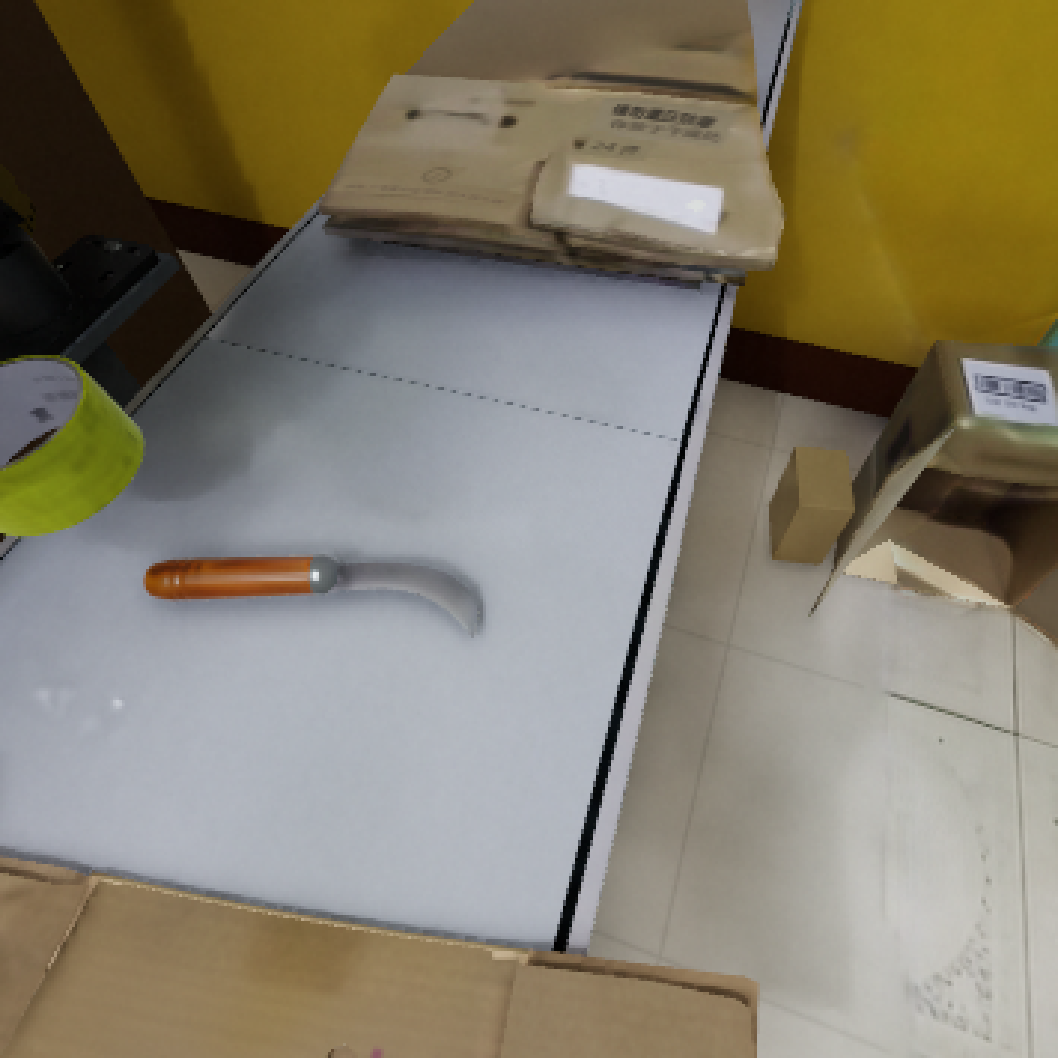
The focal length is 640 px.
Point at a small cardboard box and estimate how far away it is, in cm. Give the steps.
Location: (806, 534)
Endpoints: (812, 447), (812, 563)
Apparent size = 563 - 447 = 116 px
Physical size ≈ 23.3 cm
Depth = focal length * physical size / apparent size = 640 * 23.3 / 116 = 128.6 cm
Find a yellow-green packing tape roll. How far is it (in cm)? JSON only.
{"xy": [52, 478], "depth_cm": 30.6}
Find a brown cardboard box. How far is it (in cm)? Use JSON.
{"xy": [1023, 490], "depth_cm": 122.2}
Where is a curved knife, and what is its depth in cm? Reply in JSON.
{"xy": [314, 567], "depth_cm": 36.0}
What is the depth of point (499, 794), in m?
0.315
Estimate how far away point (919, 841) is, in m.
1.010
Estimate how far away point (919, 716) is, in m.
1.121
